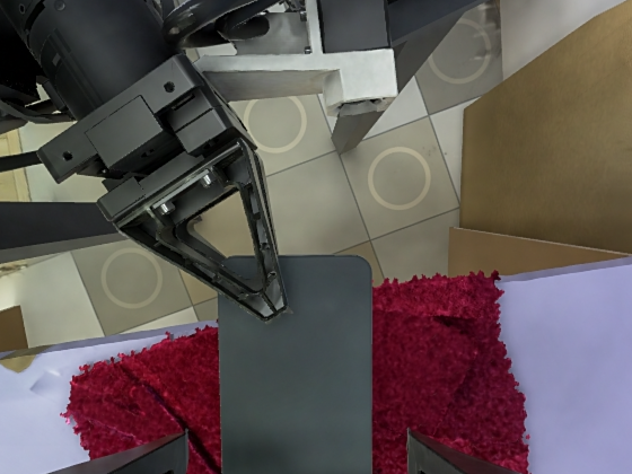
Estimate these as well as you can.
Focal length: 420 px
The spot at pixel (551,214) appears at a camera distance of 74.3 cm.
Along the camera's viewing axis, the spot at pixel (543,113) is 76.7 cm out.
Of the spot at pixel (585,300) and the spot at pixel (467,99), the one farther from the camera is the spot at pixel (467,99).
The spot at pixel (585,300) lies at a distance from the spot at pixel (543,113) of about 62.0 cm.
The direct distance between the spot at pixel (551,214) and the spot at pixel (167,352) works out to 71.0 cm.
